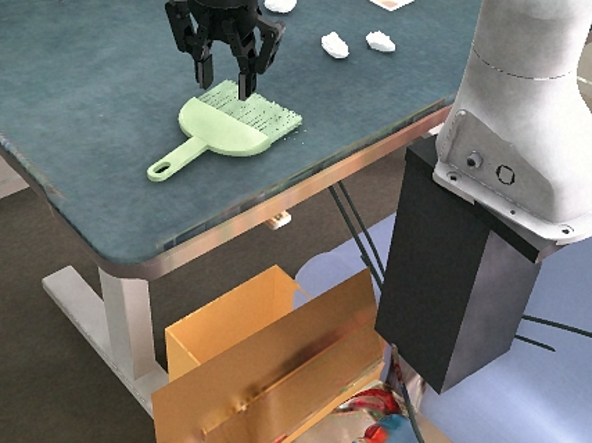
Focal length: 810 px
distance the larger white paper scrap @ (x=330, y=43) to the small green hand brush @ (x=203, y=125) (inches):
9.9
nearer the camera, the small green hand brush @ (x=203, y=125) or the point at (x=517, y=87):
point at (x=517, y=87)
distance from camera to the larger white paper scrap @ (x=330, y=43) (inches):
43.6
larger camera distance the point at (x=454, y=270) or the point at (x=555, y=56):
point at (x=454, y=270)
closer to viewer the point at (x=362, y=31) vs the point at (x=477, y=43):
point at (x=477, y=43)
